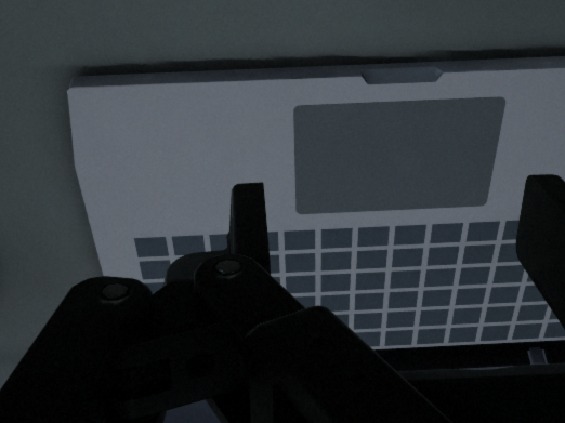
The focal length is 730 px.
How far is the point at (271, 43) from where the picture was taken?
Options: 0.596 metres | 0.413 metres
0.413 metres
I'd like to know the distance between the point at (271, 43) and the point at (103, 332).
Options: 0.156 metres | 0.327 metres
0.327 metres
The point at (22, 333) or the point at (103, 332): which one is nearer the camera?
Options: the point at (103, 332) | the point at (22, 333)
the point at (103, 332)
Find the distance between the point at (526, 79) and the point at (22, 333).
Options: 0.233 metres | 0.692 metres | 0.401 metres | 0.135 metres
0.401 metres
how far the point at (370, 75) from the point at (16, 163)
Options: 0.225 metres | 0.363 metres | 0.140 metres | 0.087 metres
0.225 metres
